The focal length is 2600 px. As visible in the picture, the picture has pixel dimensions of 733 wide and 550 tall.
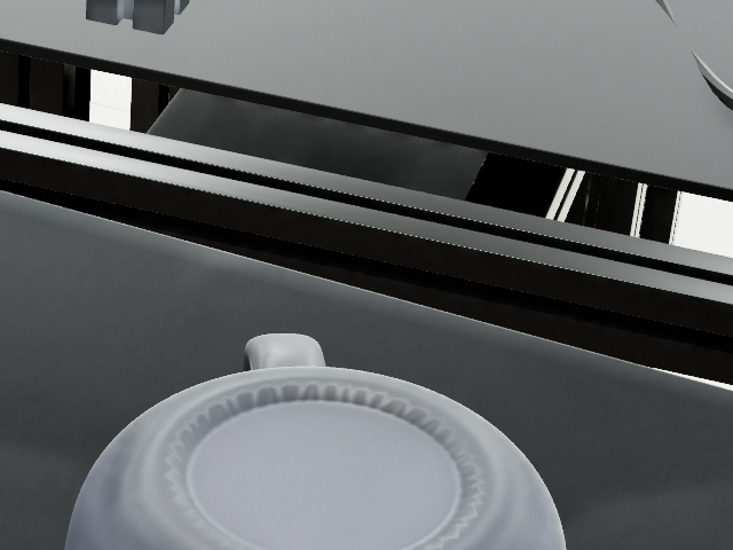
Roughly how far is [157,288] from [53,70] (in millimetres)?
583

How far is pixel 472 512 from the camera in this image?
0.456m

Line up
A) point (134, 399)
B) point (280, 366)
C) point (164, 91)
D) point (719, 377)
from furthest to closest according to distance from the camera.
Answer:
point (164, 91) > point (719, 377) > point (134, 399) > point (280, 366)

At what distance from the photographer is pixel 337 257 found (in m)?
0.859

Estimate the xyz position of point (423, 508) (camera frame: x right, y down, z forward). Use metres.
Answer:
(0.010, 0.041, 0.459)

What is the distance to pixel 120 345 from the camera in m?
0.653

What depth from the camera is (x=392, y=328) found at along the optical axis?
671 millimetres

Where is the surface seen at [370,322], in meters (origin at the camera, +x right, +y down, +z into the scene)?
(0.001, 0.012, 0.672)

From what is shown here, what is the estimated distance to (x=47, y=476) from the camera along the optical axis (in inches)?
23.78

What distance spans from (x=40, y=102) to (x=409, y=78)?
374 mm

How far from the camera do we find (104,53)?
91.9 cm

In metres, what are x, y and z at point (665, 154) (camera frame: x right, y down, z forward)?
(0.103, -0.042, 0.891)

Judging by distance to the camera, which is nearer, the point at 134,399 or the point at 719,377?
the point at 134,399

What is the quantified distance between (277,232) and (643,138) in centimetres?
13.8

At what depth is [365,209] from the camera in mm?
852

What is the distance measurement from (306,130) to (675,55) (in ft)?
1.491

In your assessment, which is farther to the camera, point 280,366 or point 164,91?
point 164,91

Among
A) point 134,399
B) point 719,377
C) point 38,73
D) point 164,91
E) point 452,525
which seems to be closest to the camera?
point 452,525

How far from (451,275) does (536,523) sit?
1.262 ft

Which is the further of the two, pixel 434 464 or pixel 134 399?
pixel 134 399

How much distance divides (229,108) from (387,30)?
454mm

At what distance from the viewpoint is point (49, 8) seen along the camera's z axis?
37.23 inches

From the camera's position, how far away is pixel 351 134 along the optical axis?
1.388 meters
